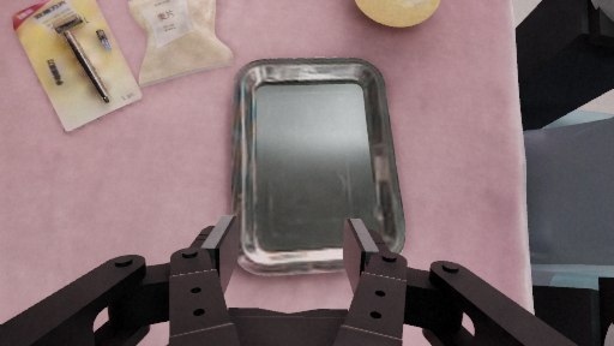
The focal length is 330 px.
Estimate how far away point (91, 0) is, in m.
0.438
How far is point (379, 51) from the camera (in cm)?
45.0
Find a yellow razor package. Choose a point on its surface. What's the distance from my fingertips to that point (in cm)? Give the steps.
Where the fingertips would meet: at (291, 240), depth ~ 15.2 cm
Yellow razor package: at (71, 37), depth ~ 40.8 cm
Forward = object depth - fingertip depth = 40.8 - 15.2 = 25.6 cm
Right of the fingertips ~ -28.2 cm
Down from the fingertips ~ -19.7 cm
Straight-line distance = sqrt(forward**2 + right**2 + down**2) = sqrt(25.6**2 + (-28.2)**2 + (-19.7)**2) = 42.9 cm
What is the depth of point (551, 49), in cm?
54.5
